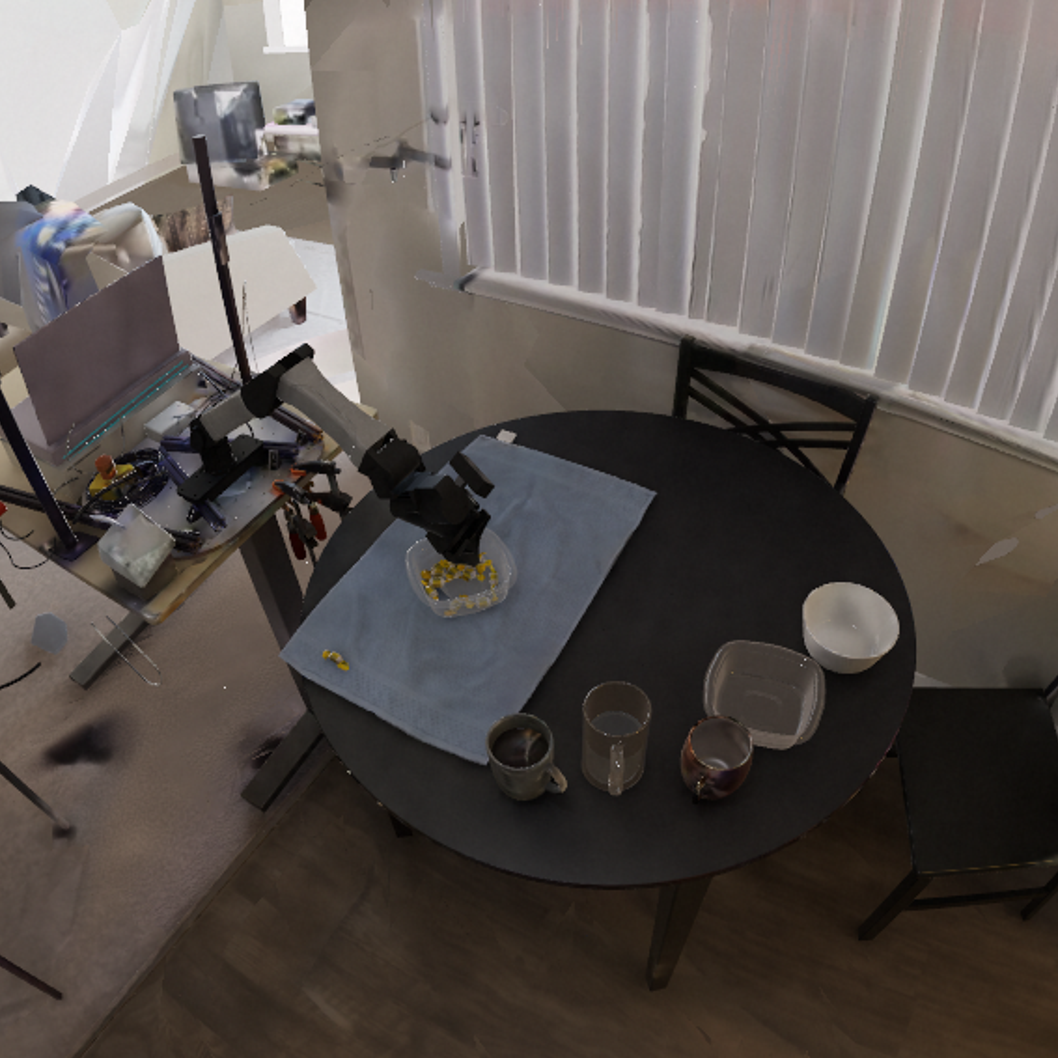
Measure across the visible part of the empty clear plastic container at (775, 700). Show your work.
True size ~ 18.3 cm
Edge pixels: (705, 674), (822, 713)
Size in pixels = sqrt((822 - 705)**2 + (713 - 674)**2) = 123 px
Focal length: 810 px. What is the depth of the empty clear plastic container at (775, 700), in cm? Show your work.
Distance = focal length * true size / size in pixels = 810 * 18.3 / 123 = 120.5 cm
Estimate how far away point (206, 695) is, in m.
2.07
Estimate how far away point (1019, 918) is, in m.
1.60
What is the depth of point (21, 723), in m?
1.96
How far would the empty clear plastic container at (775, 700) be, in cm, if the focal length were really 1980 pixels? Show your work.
Distance = focal length * true size / size in pixels = 1980 * 18.3 / 123 = 294.6 cm
